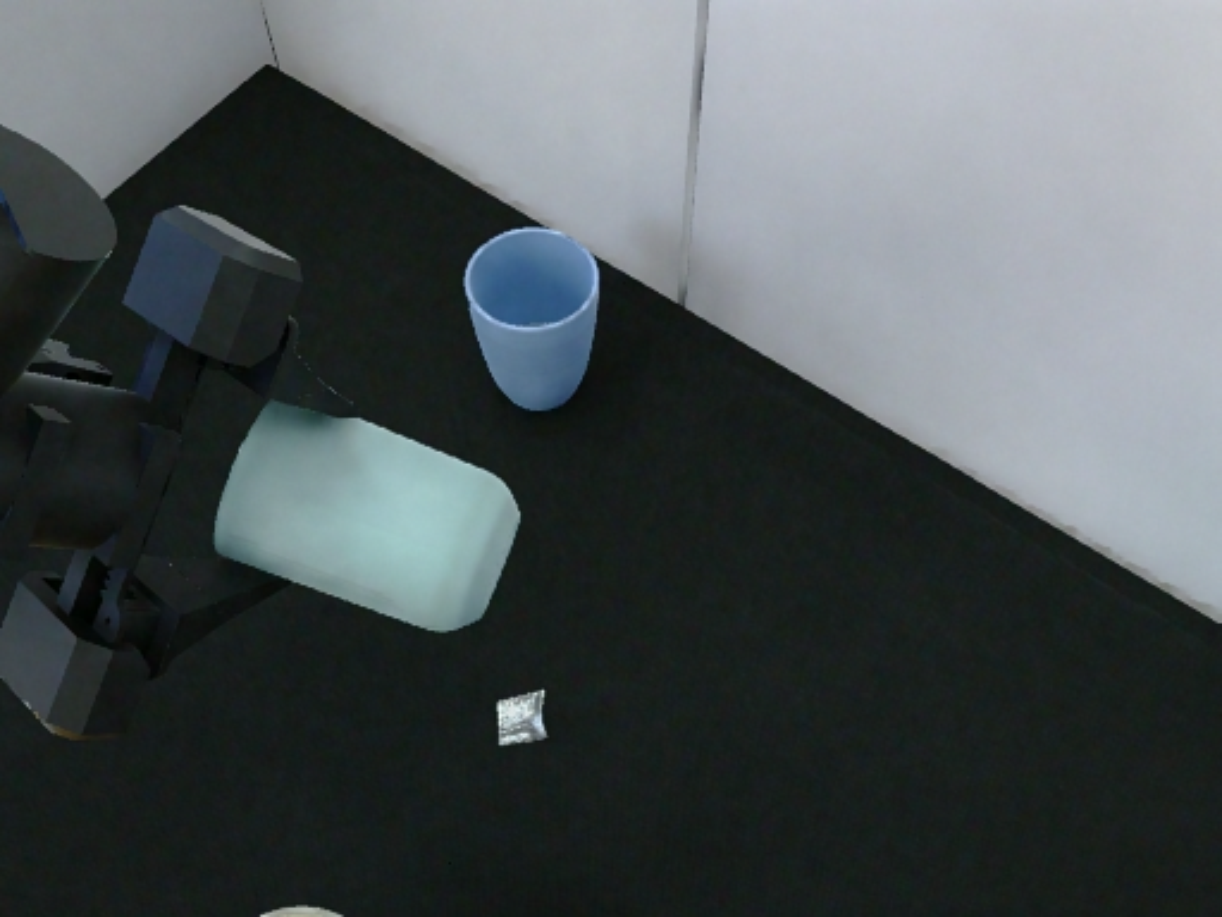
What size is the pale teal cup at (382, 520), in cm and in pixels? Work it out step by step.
Physical size ≈ 10.8 cm
Edges: (231, 466), (503, 563)
Apparent size = √((503 - 231)² + (563 - 466)²) = 289 px
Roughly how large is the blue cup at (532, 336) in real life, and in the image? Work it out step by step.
Physical size ≈ 11.6 cm
Edges: (532, 229), (532, 410)
Apparent size = 410 - 229 = 181 px
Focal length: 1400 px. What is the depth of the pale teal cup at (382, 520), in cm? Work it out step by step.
Depth = focal length × physical size / apparent size = 1400 × 10.8 / 289 = 52.3 cm
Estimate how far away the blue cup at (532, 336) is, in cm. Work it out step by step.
Depth = focal length × physical size / apparent size = 1400 × 11.6 / 181 = 89.7 cm
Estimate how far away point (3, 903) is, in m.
0.741
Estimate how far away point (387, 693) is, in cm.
80.2
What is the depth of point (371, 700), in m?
0.800
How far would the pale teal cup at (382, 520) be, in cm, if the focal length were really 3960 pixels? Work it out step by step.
Depth = focal length × physical size / apparent size = 3960 × 10.8 / 289 = 148.0 cm
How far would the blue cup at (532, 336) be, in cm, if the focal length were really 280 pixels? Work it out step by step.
Depth = focal length × physical size / apparent size = 280 × 11.6 / 181 = 17.9 cm
